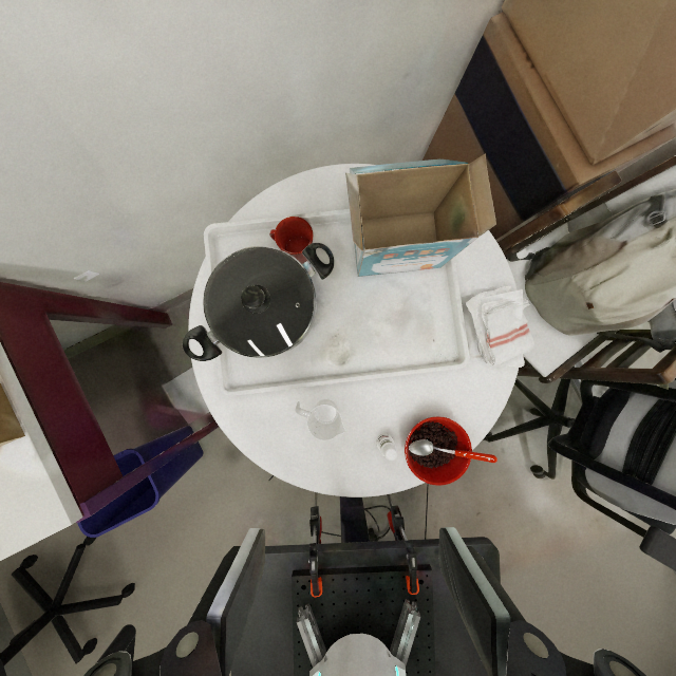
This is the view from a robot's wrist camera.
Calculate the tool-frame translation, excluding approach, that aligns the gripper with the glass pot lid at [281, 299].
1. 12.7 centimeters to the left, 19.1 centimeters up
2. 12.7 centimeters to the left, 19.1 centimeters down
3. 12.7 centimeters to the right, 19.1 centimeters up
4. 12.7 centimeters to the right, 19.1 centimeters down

1

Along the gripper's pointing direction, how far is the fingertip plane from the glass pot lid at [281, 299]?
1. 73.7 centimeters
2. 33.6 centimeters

2

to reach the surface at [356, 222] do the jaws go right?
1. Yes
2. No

1

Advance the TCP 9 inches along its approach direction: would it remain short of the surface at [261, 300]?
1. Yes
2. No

1

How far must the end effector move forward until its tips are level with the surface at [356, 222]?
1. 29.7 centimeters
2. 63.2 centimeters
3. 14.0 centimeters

1

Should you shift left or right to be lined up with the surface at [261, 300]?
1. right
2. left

2

